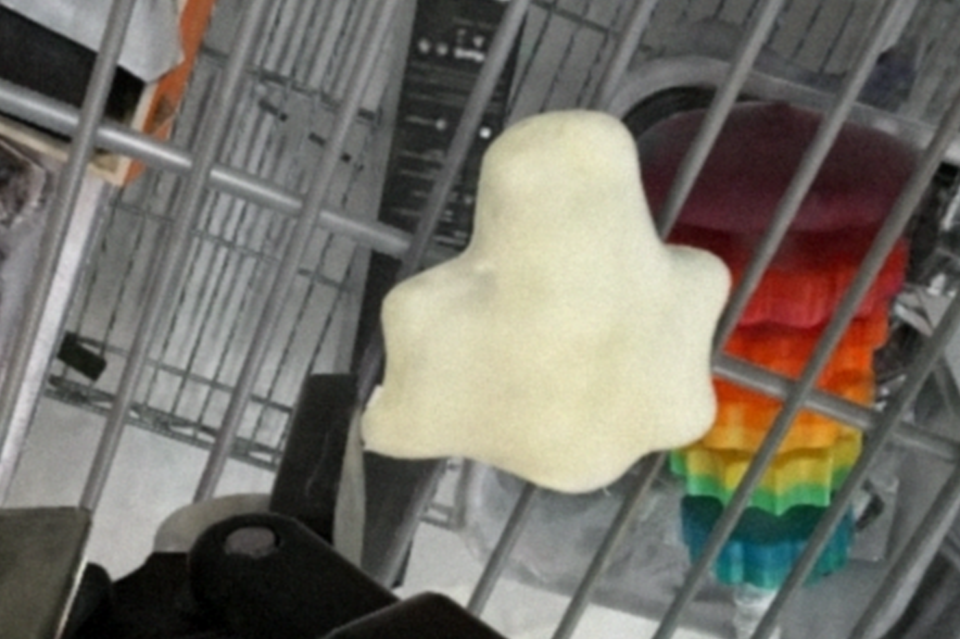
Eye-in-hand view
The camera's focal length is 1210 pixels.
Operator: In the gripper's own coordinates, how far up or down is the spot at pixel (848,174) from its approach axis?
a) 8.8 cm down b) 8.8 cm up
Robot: a
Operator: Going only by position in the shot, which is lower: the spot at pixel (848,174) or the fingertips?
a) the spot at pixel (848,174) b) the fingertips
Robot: b
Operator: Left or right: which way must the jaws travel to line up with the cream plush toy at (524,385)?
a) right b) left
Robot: b
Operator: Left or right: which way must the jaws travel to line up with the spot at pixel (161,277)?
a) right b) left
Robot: b
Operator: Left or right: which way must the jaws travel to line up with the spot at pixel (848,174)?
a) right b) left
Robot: a
